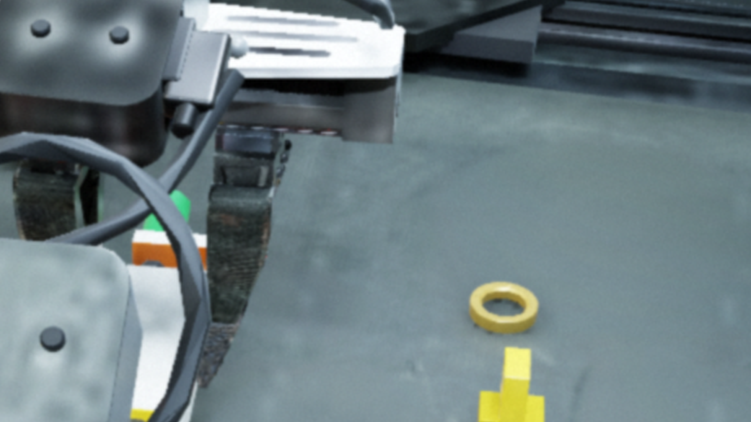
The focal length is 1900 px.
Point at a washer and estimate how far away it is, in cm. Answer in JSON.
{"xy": [476, 305], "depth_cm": 70.1}
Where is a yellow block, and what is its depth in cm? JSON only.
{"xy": [499, 414], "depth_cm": 61.7}
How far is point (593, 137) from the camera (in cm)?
80.6
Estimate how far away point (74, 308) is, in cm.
37.8
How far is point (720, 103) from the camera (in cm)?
83.1
